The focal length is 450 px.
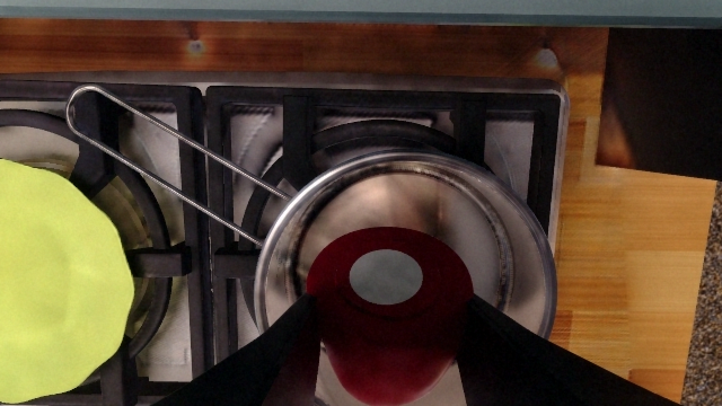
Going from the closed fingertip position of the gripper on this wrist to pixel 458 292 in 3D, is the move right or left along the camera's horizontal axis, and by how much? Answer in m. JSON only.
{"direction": "right", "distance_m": 0.018}

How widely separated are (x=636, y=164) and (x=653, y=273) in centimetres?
7.0

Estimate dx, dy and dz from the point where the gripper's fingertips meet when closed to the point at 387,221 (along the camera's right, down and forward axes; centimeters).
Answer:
(0.4, -1.9, 4.6)

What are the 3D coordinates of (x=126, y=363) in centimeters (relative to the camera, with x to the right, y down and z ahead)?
(-9.6, 6.6, 18.6)

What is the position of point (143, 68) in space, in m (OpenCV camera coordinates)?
(-0.092, -0.057, 0.191)

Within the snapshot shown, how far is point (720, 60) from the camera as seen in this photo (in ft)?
0.423

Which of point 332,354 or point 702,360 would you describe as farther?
point 702,360

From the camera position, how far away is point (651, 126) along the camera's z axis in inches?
6.29

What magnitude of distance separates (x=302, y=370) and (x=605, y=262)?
0.558 feet

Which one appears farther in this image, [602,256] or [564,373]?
[602,256]

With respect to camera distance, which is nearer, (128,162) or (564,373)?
(564,373)

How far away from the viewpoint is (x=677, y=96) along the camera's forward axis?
0.481ft

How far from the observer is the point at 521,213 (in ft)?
0.458

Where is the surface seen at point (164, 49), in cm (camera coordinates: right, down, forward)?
(-8.2, -6.5, 19.0)

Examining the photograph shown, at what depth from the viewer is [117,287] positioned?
0.557 ft

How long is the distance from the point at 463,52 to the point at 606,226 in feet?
0.331

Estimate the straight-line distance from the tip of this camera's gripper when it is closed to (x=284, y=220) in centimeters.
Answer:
3.9

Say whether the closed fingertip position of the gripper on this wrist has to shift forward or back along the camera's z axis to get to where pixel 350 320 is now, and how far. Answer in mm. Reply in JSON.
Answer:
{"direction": "back", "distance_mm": 20}

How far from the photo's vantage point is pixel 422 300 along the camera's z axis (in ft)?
0.348

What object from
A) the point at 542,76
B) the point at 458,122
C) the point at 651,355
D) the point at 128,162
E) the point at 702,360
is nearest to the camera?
the point at 128,162

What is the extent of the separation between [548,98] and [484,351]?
0.377ft

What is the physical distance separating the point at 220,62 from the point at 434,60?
0.296 feet

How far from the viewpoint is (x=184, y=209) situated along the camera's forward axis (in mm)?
180

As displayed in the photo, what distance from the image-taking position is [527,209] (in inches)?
5.47

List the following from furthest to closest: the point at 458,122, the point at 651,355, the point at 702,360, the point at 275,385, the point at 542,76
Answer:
the point at 702,360 > the point at 651,355 > the point at 542,76 > the point at 458,122 > the point at 275,385

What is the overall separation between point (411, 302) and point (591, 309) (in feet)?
0.478

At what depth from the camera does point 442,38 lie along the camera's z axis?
189mm
